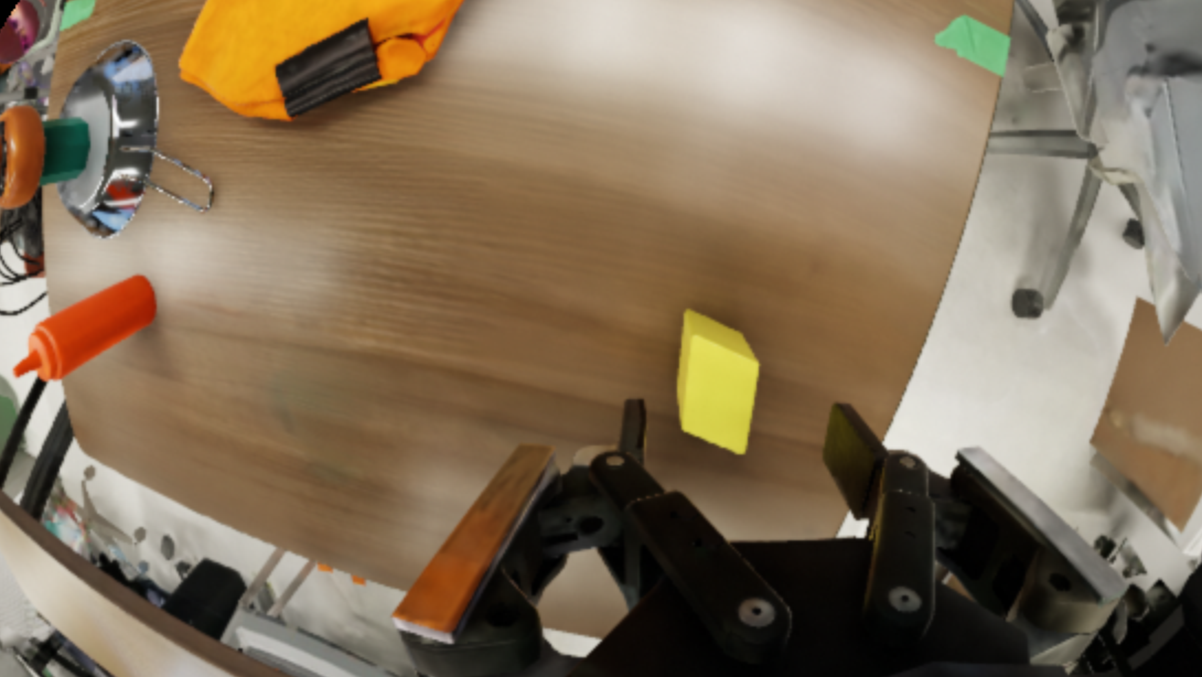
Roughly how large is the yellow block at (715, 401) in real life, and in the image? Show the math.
True size ≈ 5.1 cm
Opposite edges: (711, 443), (723, 324)
Size in the image = sqrt((723 - 711)^2 + (443 - 324)^2) = 120 px
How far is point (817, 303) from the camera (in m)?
0.217
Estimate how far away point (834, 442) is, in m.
0.157
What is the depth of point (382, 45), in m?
0.154
